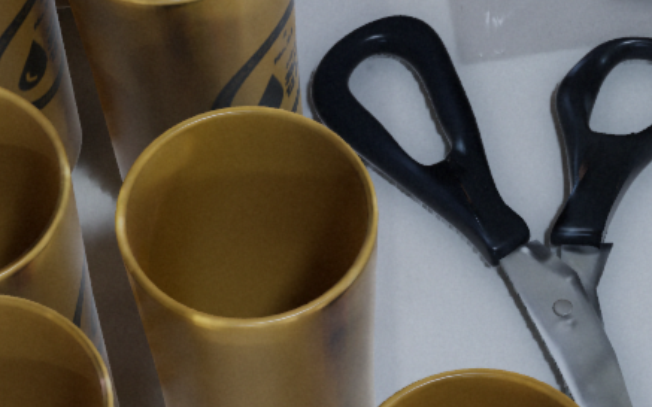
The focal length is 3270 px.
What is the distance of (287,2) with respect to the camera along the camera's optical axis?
89.2 cm

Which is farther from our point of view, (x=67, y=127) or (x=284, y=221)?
(x=67, y=127)

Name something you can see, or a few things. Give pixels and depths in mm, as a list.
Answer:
- black handled scissors (566, 303): 948 mm
- gold cup (272, 333): 804 mm

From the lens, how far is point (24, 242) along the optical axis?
90.0cm

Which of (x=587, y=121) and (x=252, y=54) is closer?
(x=252, y=54)

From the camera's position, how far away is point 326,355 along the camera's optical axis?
2.712 feet

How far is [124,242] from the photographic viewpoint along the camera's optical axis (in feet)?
2.667

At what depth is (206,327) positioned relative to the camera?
80.3 cm

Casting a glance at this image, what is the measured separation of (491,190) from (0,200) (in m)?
0.160

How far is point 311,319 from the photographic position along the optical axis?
0.805 m

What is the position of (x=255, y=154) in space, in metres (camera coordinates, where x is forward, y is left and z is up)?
(0.848, 0.018, 0.013)

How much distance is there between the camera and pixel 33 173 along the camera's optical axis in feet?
2.831

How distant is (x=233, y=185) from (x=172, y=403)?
2.39 inches

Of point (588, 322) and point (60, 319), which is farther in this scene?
point (588, 322)

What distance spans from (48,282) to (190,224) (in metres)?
0.050

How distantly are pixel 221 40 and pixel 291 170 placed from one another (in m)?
0.046

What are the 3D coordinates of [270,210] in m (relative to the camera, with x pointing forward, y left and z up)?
(0.868, 0.015, -0.002)

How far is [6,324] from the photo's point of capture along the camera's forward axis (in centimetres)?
81.3
